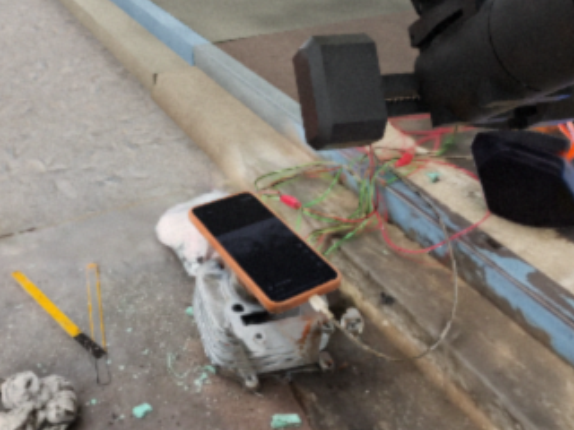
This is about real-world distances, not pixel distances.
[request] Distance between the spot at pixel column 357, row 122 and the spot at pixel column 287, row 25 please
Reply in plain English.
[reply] Looks like 92.8 centimetres.
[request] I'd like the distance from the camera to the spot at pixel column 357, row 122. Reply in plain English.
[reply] Close to 30.4 centimetres.
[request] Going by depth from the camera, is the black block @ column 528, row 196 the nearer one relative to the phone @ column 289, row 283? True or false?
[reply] False
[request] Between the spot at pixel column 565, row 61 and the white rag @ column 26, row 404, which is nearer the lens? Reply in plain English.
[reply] The spot at pixel column 565, row 61 is closer.
